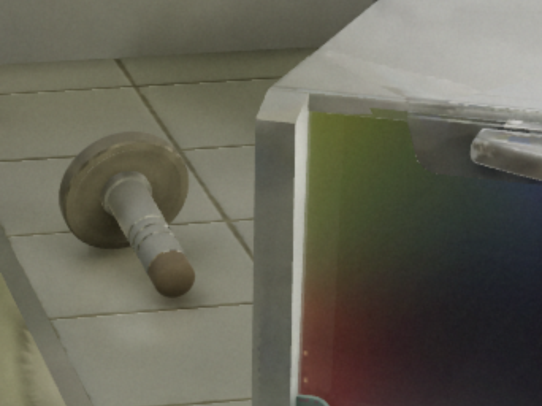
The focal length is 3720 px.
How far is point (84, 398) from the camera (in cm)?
150.5
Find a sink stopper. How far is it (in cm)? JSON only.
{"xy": [113, 213], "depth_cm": 165.2}
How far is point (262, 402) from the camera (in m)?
1.271
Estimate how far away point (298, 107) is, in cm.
123.2
